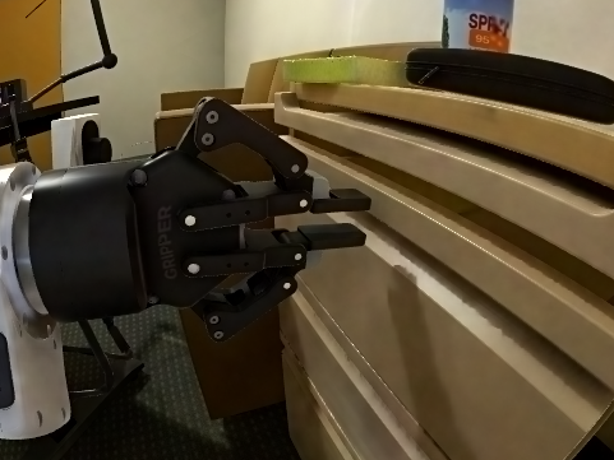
the yellow-green sponge at pixel (350,74) camera range (cm) ... 26
the black case at pixel (580,96) camera range (cm) ... 17
the spot at pixel (393,154) camera range (cm) ... 20
the spot at pixel (467,459) camera range (cm) ... 16
the spot at pixel (299,426) camera range (cm) ... 53
the spot at pixel (374,375) camera range (cm) ... 26
